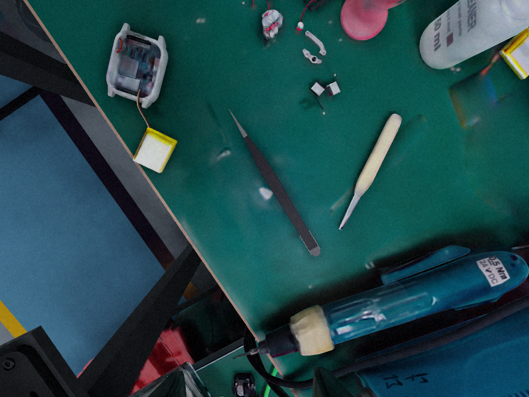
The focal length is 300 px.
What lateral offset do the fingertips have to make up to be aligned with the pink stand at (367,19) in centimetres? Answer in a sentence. The left/right gap between the gripper fingers and the pink stand measures 8.1cm to the right.
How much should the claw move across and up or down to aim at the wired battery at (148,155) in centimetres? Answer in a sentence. To aim the arm at the wired battery at (148,155), jog it 7.6cm to the left and 5.6cm up.
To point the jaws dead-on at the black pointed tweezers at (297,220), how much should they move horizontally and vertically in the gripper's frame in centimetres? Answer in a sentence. Aligning the claw with the black pointed tweezers in the gripper's frame takes 3.9cm to the right and 0.5cm up.
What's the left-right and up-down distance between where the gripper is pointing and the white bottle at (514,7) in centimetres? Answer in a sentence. To center the white bottle on the tool axis, the gripper moves 13.5cm to the right and 13.3cm up.
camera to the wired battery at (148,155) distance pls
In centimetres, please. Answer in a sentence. The estimated depth of the wired battery at (148,155) from the camera is 23.4cm.
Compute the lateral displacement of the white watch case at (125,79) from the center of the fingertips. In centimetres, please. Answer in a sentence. The horizontal offset in the image from the tool tip to the white watch case at (125,79) is 8.8cm to the left.
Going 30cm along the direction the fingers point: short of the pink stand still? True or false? false
